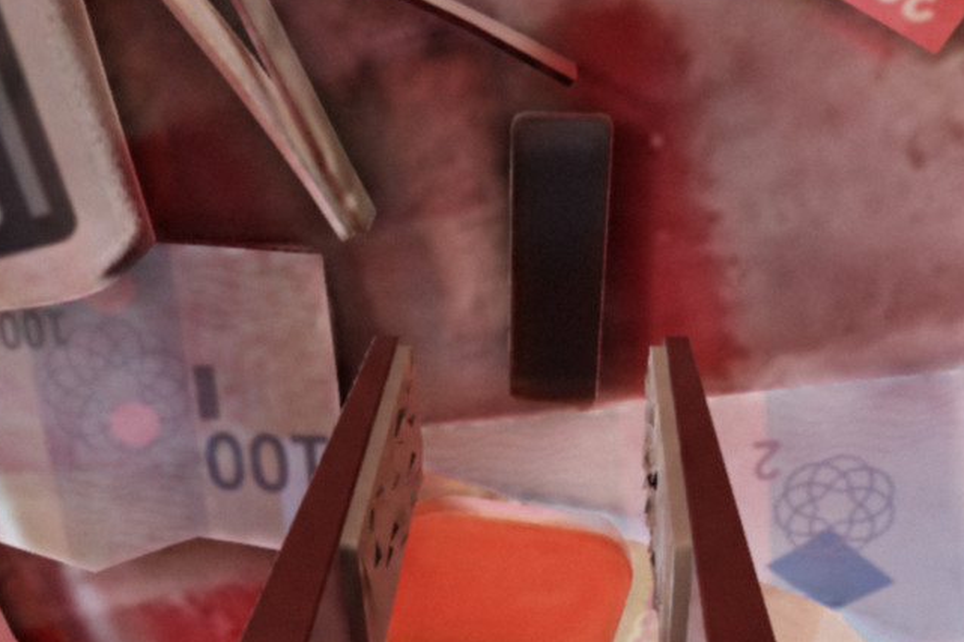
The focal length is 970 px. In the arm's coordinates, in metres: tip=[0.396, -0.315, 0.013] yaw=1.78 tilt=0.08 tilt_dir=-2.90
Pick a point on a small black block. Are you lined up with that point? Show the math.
Small black block: at (551, 289)
Spot straight below the gripper: (541, 307)
Error right in the picture ~ 0.002 m
Error up in the picture ~ 0.003 m
Picture right, in the arm's axes = (cos(yaw), sin(yaw)) = (cos(1.78), sin(1.78)) = (-0.208, 0.978)
Picture up, in the arm's axes = (-sin(yaw), cos(yaw)) = (-0.978, -0.208)
Move = error right * picture right + error up * picture up = 0.002 * (-0.208, 0.978) + 0.003 * (-0.978, -0.208) = (-0.003, 0.001) m
Goal = tip + move = (0.396, -0.315) + (-0.003, 0.001) = (0.393, -0.314) m
Length of the move = sqrt((-0.003)**2 + 0.001**2) = 0.003 m
Lined up (within 0.02 m)? 0.003 < 0.02, so yes
